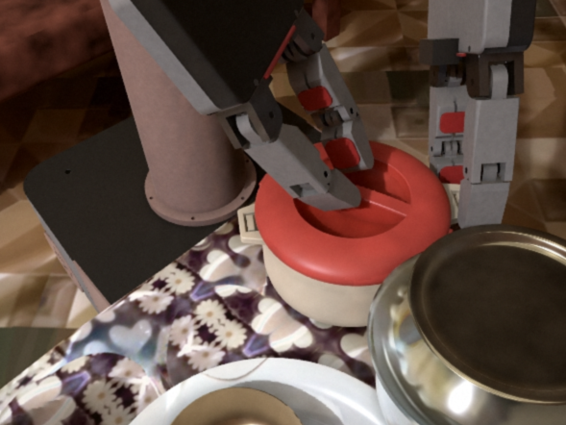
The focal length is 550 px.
[request] Taking depth into account, what's the distance between point (128, 153) and point (235, 29)? Tell me briefly.
[reply] Close to 66.4 centimetres.
[request] From point (481, 168), how far is point (159, 141)? Tell me briefly.
[reply] Estimated: 45.7 centimetres.
[request] From where this photo was taken, how far away is point (235, 29)? Tell me briefly.
[reply] About 39.6 centimetres from the camera.
